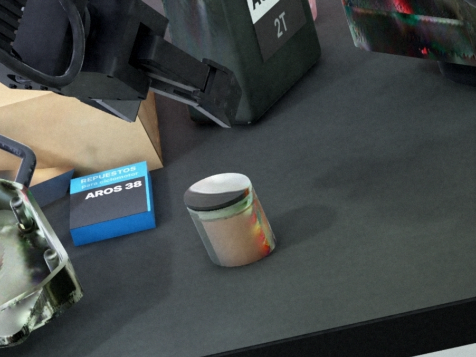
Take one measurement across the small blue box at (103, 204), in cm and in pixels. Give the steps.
Real size ≈ 6.3 cm
Edge pixels: (70, 213), (152, 193)
Size in pixels = √((152 - 70)² + (213 - 193)²) = 84 px
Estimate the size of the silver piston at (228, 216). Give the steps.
Real size ≈ 6.6 cm
Edge pixels: (210, 176), (249, 263)
Size in pixels = √((249 - 210)² + (263 - 176)²) = 95 px
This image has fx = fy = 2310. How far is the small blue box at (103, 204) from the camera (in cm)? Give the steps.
Depth = focal length · real size / size in pixels = 2310 · 6.3 / 84 = 173.2 cm
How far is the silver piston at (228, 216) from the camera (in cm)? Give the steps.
Depth = focal length · real size / size in pixels = 2310 · 6.6 / 95 = 160.5 cm
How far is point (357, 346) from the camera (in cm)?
149.7
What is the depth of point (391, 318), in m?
1.49
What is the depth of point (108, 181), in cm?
175.0
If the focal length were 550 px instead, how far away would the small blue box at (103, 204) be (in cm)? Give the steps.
Depth = focal length · real size / size in pixels = 550 · 6.3 / 84 = 41.2 cm
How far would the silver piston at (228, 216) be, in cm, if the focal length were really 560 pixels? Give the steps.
Depth = focal length · real size / size in pixels = 560 · 6.6 / 95 = 38.9 cm
